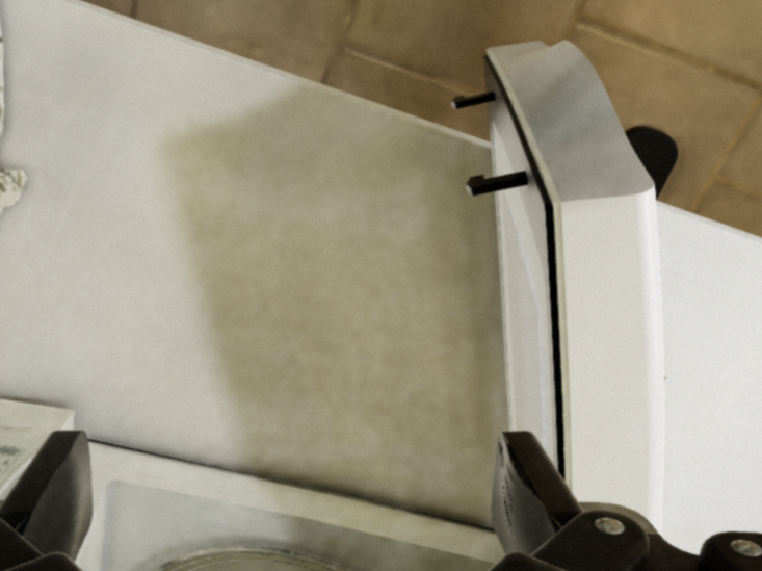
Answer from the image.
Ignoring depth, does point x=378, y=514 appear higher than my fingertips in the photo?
no
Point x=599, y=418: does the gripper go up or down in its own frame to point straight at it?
down
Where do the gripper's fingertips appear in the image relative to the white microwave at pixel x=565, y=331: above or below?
below
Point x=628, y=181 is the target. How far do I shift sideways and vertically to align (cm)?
11.9 right / 4.2 up
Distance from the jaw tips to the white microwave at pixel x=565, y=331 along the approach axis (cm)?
14.1
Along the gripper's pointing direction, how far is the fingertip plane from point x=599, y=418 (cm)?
14.3
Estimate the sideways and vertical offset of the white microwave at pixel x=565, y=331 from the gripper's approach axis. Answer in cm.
10.4 right / 1.6 down
